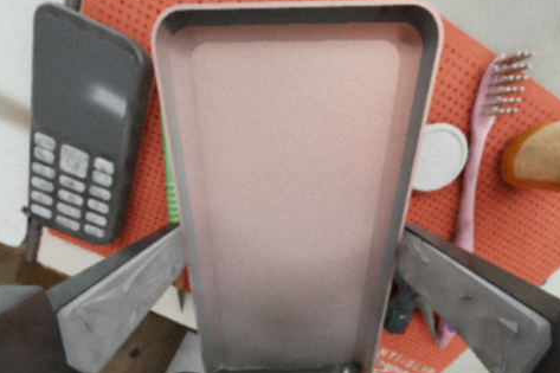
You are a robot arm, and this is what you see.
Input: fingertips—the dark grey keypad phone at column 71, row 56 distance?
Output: 12.4 cm
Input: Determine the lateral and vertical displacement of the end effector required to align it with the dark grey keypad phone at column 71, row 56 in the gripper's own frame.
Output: left 9.5 cm and up 7.2 cm
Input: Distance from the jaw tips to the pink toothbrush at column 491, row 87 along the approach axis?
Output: 4.3 cm
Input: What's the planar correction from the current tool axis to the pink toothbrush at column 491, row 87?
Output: right 9.4 cm and up 6.1 cm
